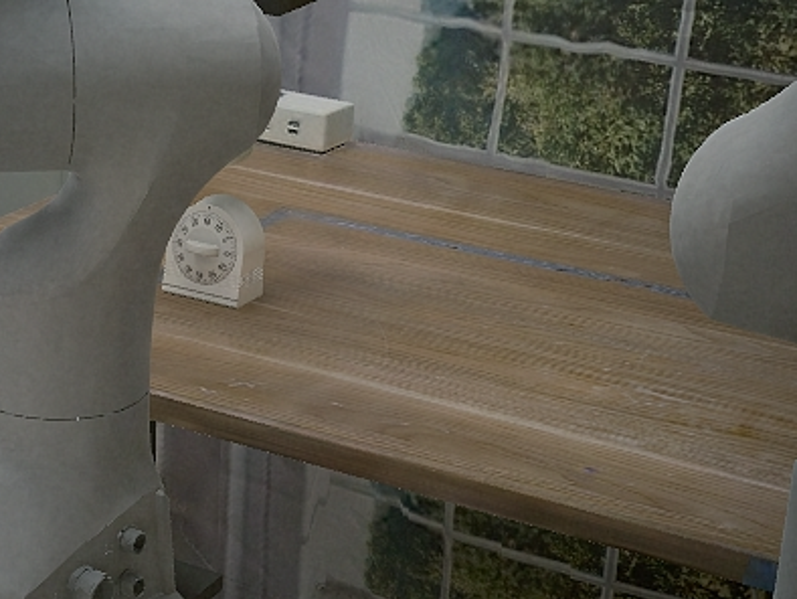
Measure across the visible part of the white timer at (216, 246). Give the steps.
True size ~ 9.7 cm
Edges: (210, 303), (223, 194)
Apparent size = sqrt((223 - 210)**2 + (303 - 194)**2) = 110 px
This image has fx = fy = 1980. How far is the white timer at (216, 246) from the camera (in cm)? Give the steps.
Distance = focal length * true size / apparent size = 1980 * 9.7 / 110 = 174.6 cm
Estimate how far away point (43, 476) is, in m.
1.16
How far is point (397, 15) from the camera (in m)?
2.22
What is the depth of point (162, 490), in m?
1.21
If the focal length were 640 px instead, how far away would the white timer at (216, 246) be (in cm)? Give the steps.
Distance = focal length * true size / apparent size = 640 * 9.7 / 110 = 56.4 cm
